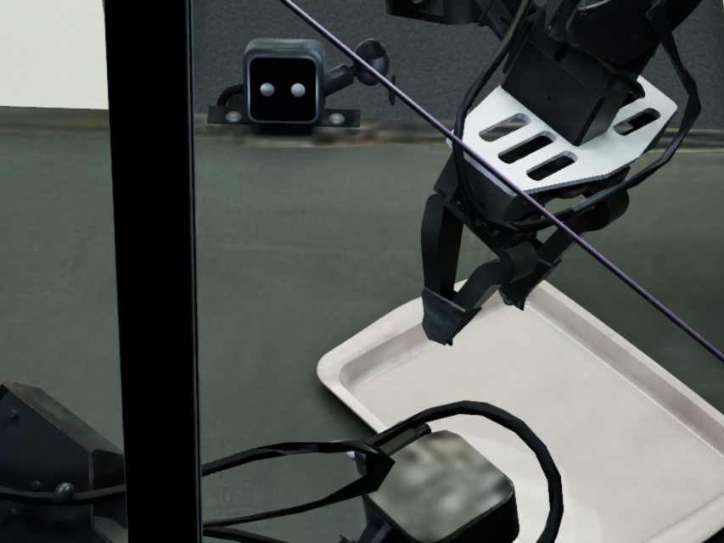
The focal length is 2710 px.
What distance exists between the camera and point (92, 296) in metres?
1.48

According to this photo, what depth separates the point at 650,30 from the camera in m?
1.16

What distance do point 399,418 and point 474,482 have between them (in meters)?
0.38

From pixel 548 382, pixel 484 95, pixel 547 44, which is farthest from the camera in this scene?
pixel 484 95

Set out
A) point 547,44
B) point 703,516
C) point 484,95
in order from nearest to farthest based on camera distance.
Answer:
point 547,44 → point 703,516 → point 484,95

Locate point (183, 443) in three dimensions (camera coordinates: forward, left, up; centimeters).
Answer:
(74.2, 4.9, -4.7)

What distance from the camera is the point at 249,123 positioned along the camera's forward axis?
1608 mm

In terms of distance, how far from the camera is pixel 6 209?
154.0 cm

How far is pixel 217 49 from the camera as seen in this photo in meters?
2.22

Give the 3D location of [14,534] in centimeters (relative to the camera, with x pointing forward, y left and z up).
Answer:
(95.9, 12.3, -9.3)

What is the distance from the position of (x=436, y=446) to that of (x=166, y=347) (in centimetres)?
33.1

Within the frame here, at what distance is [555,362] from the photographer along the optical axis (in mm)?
1443

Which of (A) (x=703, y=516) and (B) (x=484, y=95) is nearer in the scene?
(A) (x=703, y=516)

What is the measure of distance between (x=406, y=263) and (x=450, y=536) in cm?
51.1

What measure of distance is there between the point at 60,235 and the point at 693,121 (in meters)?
0.47

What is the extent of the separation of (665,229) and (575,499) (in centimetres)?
23.2

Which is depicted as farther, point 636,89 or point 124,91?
point 636,89

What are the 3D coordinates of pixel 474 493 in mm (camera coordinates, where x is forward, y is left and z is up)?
(1020, -42, -84)

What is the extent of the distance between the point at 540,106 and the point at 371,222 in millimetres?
335

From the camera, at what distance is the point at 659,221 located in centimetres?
154.2

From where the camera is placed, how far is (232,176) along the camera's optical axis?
5.144 ft

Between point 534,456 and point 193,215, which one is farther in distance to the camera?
point 534,456

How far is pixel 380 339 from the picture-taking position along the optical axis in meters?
1.44
